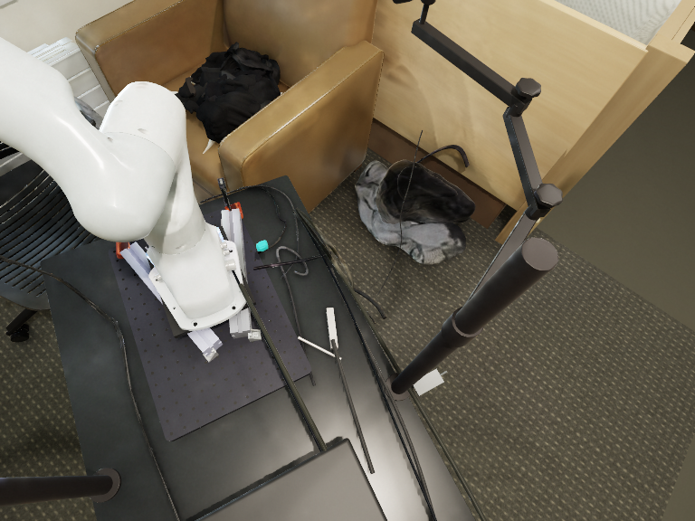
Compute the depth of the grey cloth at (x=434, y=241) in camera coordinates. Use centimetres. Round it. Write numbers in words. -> one hundred eighty-two centimetres
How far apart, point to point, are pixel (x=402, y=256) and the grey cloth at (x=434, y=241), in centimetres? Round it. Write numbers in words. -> sixteen centimetres
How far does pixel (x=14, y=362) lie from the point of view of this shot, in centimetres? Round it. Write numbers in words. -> one hundred fifty-four centimetres
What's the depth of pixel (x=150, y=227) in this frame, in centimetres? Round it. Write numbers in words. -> fifty-seven centimetres
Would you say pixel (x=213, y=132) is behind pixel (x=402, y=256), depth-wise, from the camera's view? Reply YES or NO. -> NO
